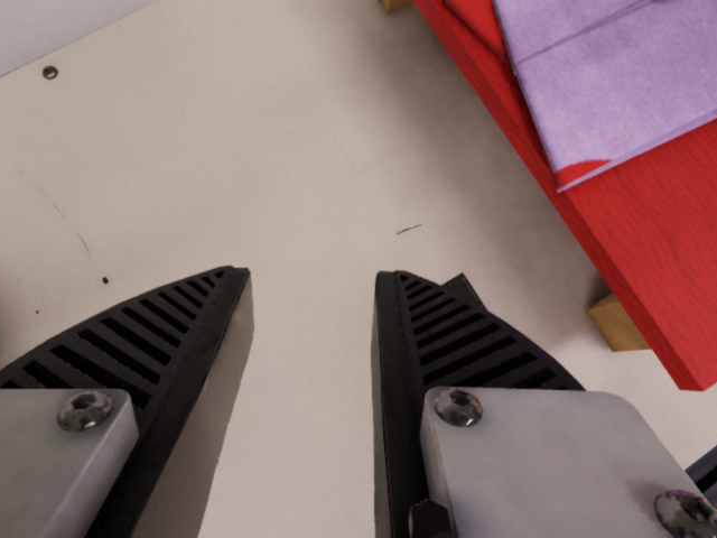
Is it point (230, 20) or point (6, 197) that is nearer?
point (6, 197)

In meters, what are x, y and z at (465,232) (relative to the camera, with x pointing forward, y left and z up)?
(0.390, -0.093, 0.032)

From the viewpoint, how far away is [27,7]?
0.381 metres

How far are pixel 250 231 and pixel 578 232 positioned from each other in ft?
0.837

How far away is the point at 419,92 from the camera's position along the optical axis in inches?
16.52

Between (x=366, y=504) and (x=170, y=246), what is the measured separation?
0.261 meters

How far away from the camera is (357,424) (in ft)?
1.165

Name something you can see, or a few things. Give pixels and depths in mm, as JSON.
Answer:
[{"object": "red board", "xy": [706, 317], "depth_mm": 270}]

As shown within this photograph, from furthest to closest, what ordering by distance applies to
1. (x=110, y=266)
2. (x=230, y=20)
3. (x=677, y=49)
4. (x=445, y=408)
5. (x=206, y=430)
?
1. (x=230, y=20)
2. (x=110, y=266)
3. (x=677, y=49)
4. (x=206, y=430)
5. (x=445, y=408)

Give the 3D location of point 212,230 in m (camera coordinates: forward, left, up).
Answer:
(0.389, 0.125, 0.033)

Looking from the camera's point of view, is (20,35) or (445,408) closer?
(445,408)

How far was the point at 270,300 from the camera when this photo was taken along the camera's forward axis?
1.233 feet

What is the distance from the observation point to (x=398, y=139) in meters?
0.409

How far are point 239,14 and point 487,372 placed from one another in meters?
0.461

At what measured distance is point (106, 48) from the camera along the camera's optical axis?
42.7cm

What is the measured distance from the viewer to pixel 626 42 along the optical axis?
0.990 feet

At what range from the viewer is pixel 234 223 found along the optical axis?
15.36 inches

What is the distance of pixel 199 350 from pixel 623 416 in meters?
0.074
